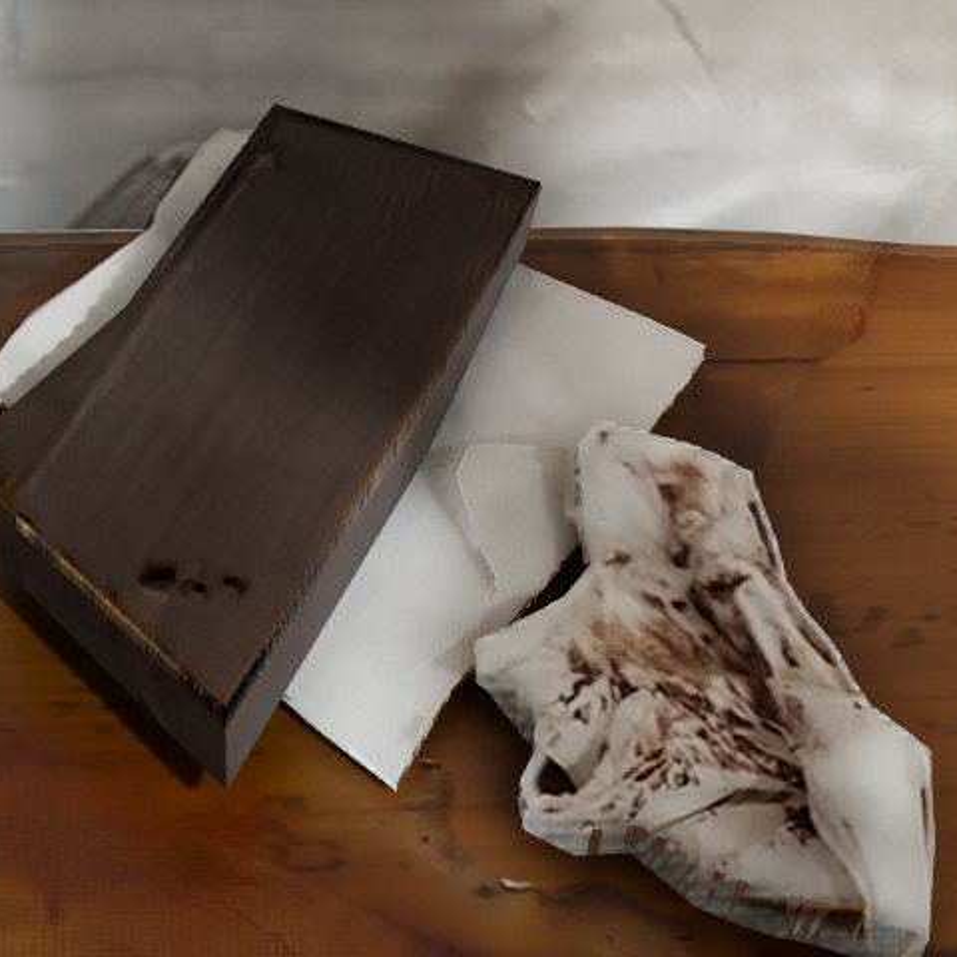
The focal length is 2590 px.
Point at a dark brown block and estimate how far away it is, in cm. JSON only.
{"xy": [365, 325], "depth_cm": 46.6}
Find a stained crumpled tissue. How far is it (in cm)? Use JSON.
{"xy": [680, 637], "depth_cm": 44.2}
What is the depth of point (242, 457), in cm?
44.1
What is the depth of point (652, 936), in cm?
42.0
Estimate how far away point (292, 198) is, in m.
0.488
